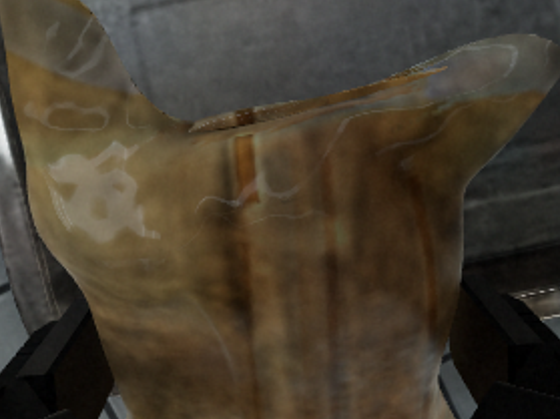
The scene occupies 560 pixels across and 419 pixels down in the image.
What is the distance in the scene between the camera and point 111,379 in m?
0.149

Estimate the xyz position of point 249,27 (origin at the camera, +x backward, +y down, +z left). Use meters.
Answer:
(-0.205, -0.063, 0.010)

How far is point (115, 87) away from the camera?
0.102 m

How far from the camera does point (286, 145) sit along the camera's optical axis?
0.334 ft

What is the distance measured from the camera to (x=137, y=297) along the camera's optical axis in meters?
0.112

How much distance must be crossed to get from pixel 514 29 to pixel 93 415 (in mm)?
173

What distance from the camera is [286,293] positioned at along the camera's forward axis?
0.360ft

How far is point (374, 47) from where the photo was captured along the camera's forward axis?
0.206m

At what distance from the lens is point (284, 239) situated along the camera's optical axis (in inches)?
4.03

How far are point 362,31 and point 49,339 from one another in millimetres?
139

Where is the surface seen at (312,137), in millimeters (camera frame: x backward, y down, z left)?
(-102, -13, -6)

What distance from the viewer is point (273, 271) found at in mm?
106

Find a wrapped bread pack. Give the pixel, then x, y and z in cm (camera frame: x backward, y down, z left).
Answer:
(265, 291), at (-11.0, 1.4, 0.2)

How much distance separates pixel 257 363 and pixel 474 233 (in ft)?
0.404

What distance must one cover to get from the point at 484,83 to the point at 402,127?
0.053 feet
